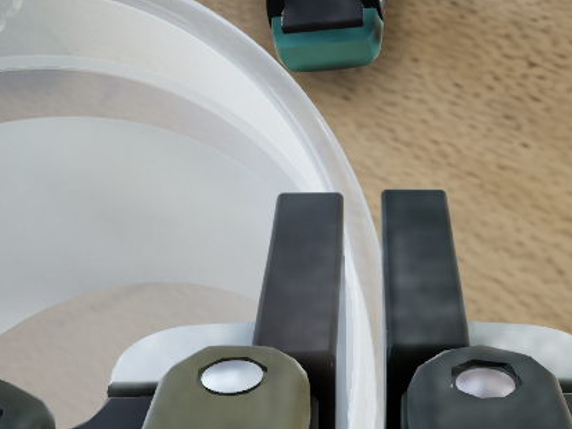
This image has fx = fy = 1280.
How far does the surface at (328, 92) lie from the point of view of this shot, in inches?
12.5 in

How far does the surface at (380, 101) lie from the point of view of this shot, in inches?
12.3 in

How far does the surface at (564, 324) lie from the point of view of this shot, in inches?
10.8 in

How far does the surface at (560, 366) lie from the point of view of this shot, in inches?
4.2 in

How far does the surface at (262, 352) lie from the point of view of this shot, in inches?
4.0 in

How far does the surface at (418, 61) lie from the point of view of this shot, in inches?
12.4 in

